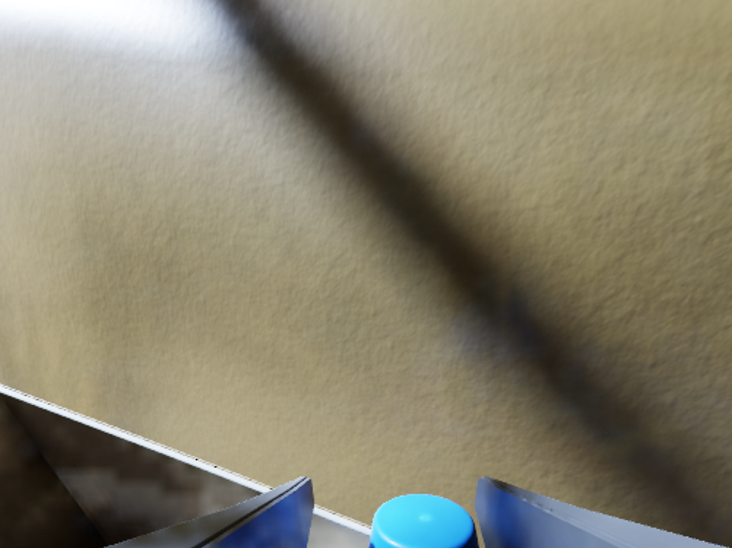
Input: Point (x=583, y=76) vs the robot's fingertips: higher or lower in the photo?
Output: higher
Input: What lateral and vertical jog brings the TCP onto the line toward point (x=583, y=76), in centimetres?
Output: right: 5.7 and up: 10.7
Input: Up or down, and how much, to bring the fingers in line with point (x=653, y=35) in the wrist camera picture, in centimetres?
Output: up: 11.7
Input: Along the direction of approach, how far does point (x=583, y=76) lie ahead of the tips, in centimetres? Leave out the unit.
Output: 5.8
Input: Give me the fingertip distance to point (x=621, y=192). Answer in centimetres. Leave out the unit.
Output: 11.3
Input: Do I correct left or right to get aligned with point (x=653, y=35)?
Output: right
